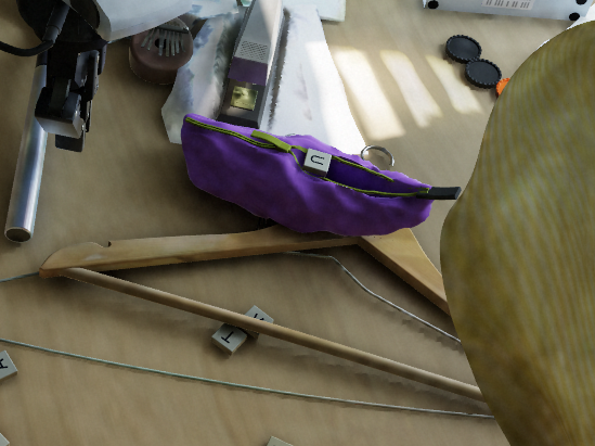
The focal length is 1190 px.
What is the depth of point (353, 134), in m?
0.996
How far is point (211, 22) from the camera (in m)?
1.054
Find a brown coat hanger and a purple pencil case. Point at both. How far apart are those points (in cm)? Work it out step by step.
Brown coat hanger: pixel (279, 237), depth ≈ 90.6 cm
Purple pencil case: pixel (207, 149), depth ≈ 92.5 cm
Gap across the image ≈ 8.7 cm
Depth gap = 92.5 - 90.6 = 1.9 cm
Total distance = √(gap across the image² + depth gap²) = √(8.7² + 1.9²) = 8.9 cm
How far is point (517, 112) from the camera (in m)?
0.430
